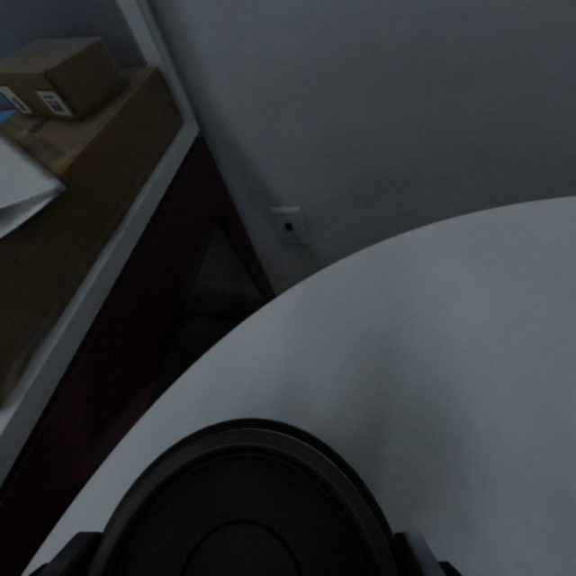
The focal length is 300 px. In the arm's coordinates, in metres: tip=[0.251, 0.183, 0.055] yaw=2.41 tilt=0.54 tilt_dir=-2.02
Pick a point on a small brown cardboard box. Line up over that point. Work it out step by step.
Small brown cardboard box: pixel (57, 78)
Going straight down, the gripper lands at: (298, 507)
Offset right in the image: about -0.230 m
Offset up in the image: about 0.366 m
Image right, in the arm's axes = (cos(yaw), sin(yaw)) = (cos(2.41), sin(2.41)) = (-0.744, 0.668)
Image up, in the arm's axes = (-sin(yaw), cos(yaw)) = (-0.668, -0.744)
Move = offset right * image right + offset up * image up = -0.230 * (-0.744, 0.668) + 0.366 * (-0.668, -0.744) = (-0.073, -0.426) m
New position = tip + move = (0.251, 0.183) + (-0.073, -0.426) = (0.178, -0.243) m
Distance to move = sqrt((-0.073)^2 + (-0.426)^2) = 0.432 m
Already lined up (within 0.02 m)? 0.432 >= 0.02, so no
